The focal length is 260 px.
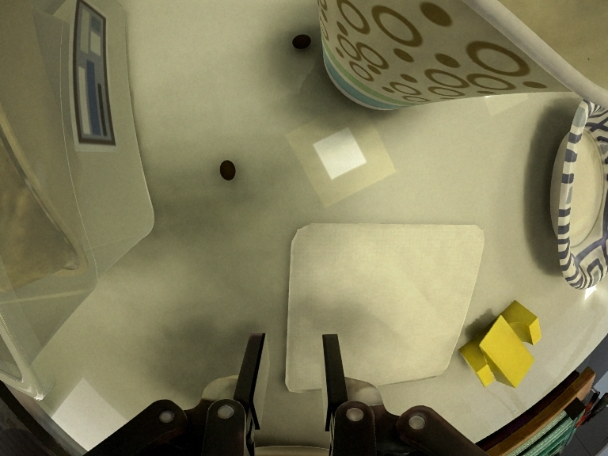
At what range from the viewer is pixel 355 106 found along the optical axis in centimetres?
12.4

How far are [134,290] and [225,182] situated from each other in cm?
10.3

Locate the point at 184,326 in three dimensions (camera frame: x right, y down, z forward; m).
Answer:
(-0.082, 0.068, 0.159)

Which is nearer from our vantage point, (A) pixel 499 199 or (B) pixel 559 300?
(A) pixel 499 199

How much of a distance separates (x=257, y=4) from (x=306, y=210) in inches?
4.82

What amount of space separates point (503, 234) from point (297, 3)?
192mm

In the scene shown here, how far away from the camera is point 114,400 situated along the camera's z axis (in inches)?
7.53

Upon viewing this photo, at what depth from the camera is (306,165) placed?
13.3 centimetres

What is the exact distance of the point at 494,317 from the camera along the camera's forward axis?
16.0cm

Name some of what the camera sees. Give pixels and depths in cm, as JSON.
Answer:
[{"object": "yellow block", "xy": [504, 359], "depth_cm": 13.4}, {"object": "white napkin", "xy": [376, 305], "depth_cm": 15.2}]

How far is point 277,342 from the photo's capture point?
161mm

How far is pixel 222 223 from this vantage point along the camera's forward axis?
0.461ft

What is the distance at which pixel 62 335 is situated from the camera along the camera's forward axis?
0.170m

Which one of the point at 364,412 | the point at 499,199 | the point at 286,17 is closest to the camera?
the point at 364,412

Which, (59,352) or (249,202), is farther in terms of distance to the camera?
(59,352)

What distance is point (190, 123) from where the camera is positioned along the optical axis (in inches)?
4.96

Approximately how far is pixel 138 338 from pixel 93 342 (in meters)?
0.065

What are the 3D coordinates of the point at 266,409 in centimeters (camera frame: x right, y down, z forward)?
(-3.1, 15.1, 18.1)
